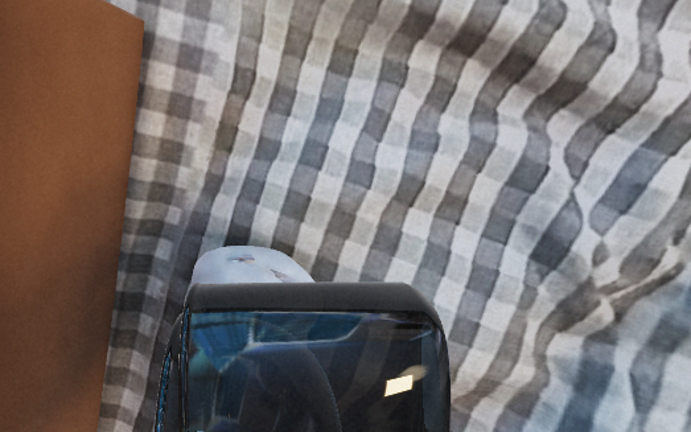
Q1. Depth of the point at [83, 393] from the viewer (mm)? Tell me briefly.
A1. Depth: 176 millimetres.

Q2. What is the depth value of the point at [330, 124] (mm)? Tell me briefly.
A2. Estimated at 177 millimetres.

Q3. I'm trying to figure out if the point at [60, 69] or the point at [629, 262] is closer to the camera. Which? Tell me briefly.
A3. Pretty sure it's the point at [60, 69].

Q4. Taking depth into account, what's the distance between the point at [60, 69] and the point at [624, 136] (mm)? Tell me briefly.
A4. Straight line: 185 millimetres.

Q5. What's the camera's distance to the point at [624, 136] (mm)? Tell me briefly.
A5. Looks like 177 millimetres.

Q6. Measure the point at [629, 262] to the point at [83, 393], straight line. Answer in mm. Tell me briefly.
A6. My estimate is 217 millimetres.

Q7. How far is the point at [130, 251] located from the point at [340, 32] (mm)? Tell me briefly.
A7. The distance is about 122 millimetres.

